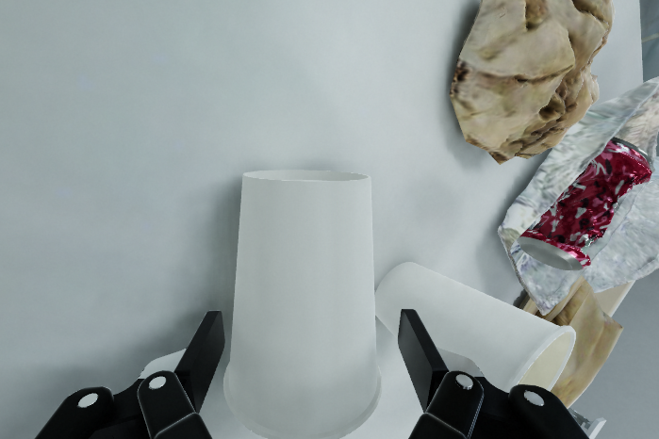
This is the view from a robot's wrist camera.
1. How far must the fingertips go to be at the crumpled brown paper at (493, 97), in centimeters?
About 16cm.
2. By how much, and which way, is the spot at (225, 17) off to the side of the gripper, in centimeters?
Left by 3cm.
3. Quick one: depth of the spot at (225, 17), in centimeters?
About 12cm.
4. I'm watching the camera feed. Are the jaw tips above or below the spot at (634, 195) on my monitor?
Below.
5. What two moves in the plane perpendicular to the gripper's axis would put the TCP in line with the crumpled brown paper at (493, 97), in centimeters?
Right by 11cm, up by 11cm.
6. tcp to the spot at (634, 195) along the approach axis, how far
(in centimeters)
About 19cm.
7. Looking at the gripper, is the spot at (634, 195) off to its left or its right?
Right.
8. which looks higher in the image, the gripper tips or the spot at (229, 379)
The gripper tips.
